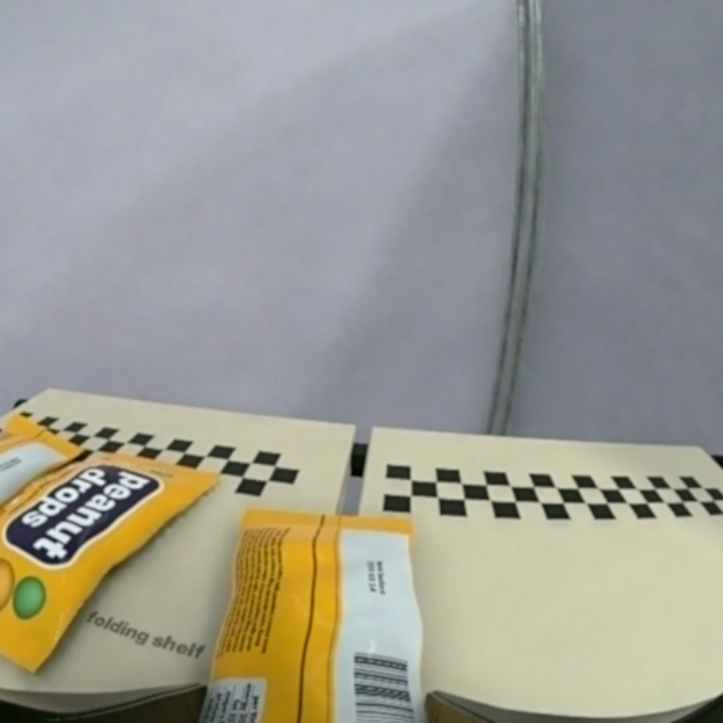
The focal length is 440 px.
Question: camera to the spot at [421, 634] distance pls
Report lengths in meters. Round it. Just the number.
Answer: 0.10

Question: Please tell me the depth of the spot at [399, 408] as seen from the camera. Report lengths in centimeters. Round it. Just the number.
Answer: 57

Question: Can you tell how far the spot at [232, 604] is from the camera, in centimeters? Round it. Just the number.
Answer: 11

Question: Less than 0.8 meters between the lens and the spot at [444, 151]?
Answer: yes

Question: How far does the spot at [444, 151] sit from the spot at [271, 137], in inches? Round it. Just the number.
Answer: 8

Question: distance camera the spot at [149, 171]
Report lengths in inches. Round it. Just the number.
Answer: 15

